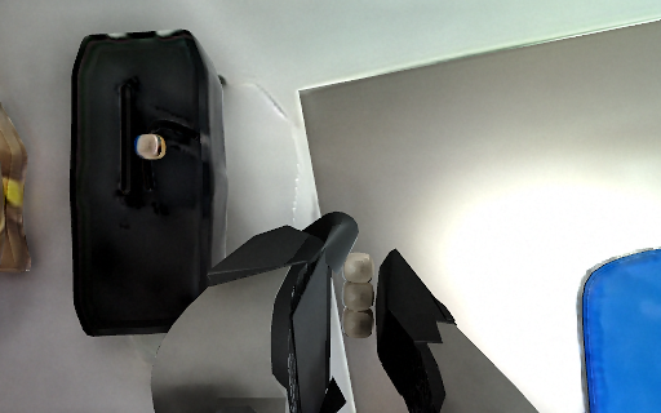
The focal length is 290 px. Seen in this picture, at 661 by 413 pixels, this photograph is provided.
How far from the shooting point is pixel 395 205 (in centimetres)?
12.4

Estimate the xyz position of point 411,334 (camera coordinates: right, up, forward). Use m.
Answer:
(0.017, -0.028, 0.062)

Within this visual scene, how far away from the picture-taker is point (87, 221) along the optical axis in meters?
0.110

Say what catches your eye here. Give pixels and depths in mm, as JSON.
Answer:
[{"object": "small beige crown", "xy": [151, 146], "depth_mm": 103}, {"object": "dental bridge", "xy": [355, 293], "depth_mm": 88}]

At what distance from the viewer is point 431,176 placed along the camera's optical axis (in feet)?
0.404

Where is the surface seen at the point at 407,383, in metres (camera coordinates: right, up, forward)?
(0.018, -0.042, 0.068)

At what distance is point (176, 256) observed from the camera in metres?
0.109

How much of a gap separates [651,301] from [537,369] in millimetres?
52

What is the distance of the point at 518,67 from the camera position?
0.122 meters

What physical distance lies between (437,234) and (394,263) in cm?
5.0

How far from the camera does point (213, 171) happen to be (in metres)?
0.106

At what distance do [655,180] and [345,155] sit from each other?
0.127 meters

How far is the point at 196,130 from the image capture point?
0.109 meters

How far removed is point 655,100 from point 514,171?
2.50 inches

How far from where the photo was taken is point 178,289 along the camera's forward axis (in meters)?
0.109
